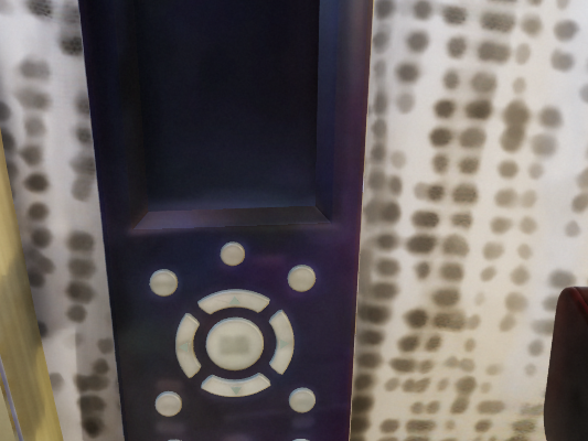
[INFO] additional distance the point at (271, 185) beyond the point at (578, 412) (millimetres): 91
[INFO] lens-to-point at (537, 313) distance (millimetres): 212
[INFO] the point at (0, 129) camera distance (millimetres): 187
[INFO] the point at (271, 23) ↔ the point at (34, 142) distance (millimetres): 62
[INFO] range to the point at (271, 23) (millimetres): 171
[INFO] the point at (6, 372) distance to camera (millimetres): 182
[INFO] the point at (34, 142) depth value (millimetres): 188
